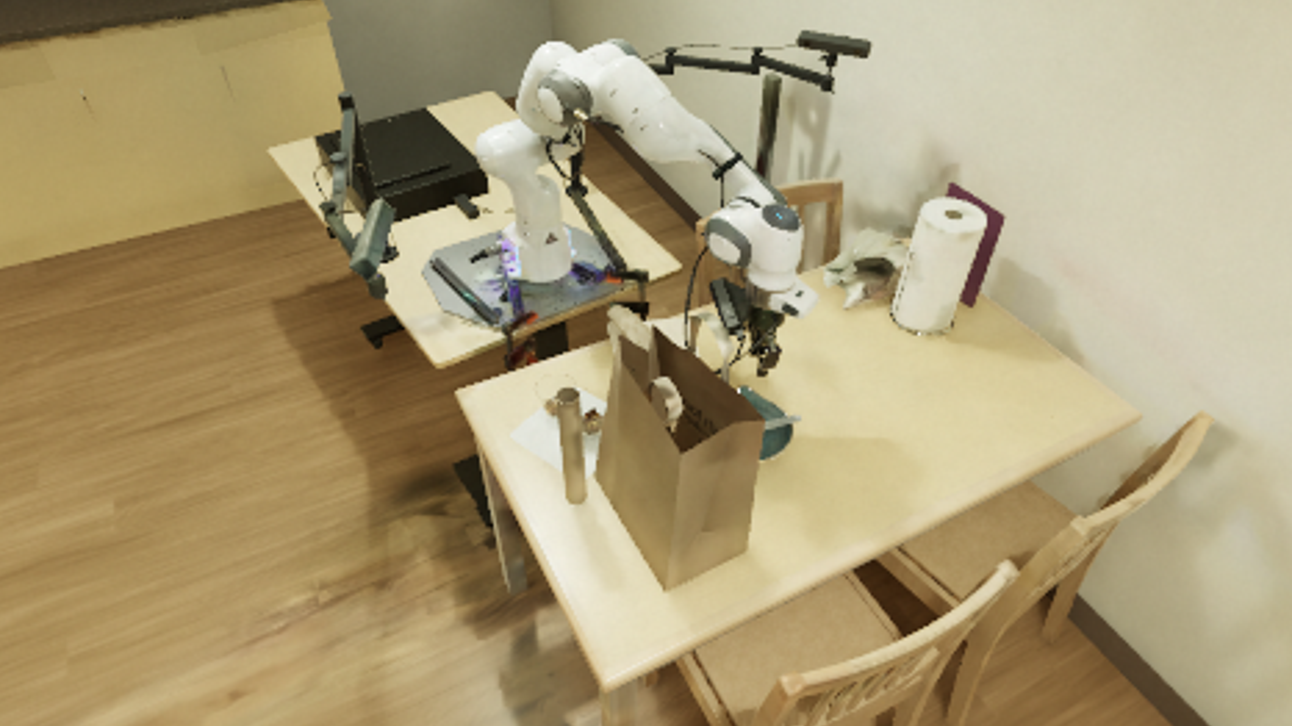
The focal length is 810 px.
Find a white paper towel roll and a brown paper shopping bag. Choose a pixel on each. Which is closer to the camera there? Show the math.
White paper towel roll: pixel (949, 261), depth ~ 180.6 cm
Brown paper shopping bag: pixel (688, 516), depth ~ 134.3 cm
Compare the depths: 134.3 < 180.6
Closer to the camera: brown paper shopping bag
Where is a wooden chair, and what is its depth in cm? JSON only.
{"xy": [819, 663], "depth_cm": 169.4}
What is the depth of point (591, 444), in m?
1.681
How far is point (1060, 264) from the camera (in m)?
1.919
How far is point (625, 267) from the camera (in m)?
2.058
